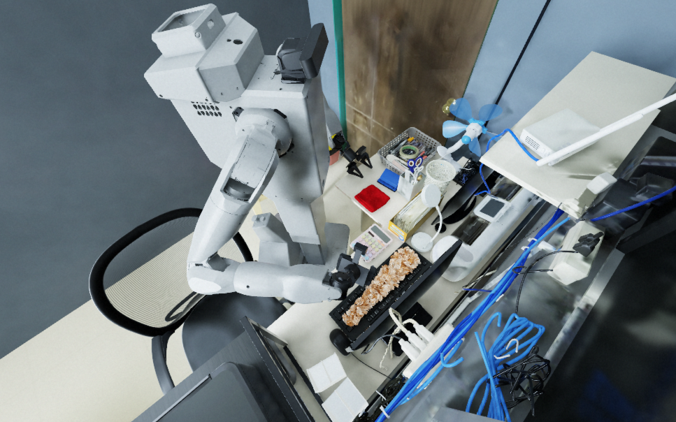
Of the surface at [516, 311] and the orange fluffy duster at pixel [383, 282], the camera is farther from the orange fluffy duster at pixel [383, 282].
Of the surface at [389, 69] and the surface at [669, 155], the camera is farther from the surface at [389, 69].
Of the surface at [154, 335] and the surface at [59, 172], the camera is farther from the surface at [59, 172].
